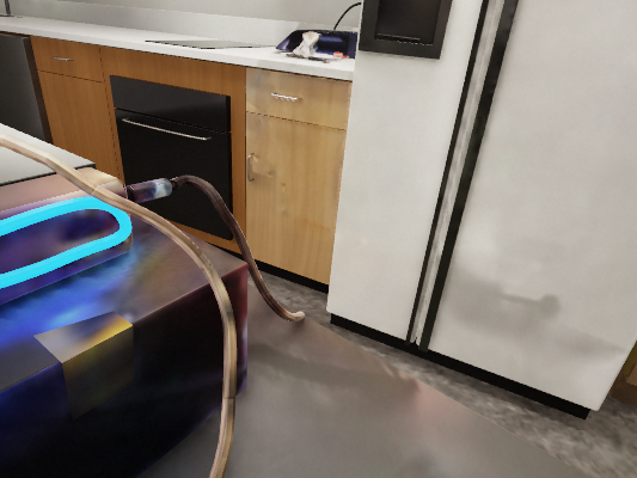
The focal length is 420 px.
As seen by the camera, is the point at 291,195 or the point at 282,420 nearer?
the point at 282,420

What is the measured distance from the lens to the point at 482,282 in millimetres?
1193

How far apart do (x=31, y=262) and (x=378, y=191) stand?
1108 millimetres

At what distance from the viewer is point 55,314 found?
0.576ft

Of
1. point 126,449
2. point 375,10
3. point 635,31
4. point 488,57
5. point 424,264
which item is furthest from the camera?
point 424,264

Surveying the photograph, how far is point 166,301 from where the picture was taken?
0.622ft

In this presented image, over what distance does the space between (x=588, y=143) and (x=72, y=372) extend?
1.09 m

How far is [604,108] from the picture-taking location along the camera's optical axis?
2.991 feet

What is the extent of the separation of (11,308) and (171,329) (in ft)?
0.21

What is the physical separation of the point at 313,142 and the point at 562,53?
75.6 centimetres

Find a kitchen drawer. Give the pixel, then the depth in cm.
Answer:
[281,87], 141.0 cm

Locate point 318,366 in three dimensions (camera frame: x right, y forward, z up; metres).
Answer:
(0.000, 0.290, -0.087)

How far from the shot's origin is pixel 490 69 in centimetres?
97.0

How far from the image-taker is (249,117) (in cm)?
151.6

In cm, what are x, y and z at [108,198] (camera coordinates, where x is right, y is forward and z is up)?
(-8.4, 16.8, 1.6)

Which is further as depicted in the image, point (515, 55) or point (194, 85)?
point (194, 85)

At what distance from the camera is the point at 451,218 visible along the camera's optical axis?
1148 millimetres

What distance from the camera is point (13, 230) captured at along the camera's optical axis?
166 mm
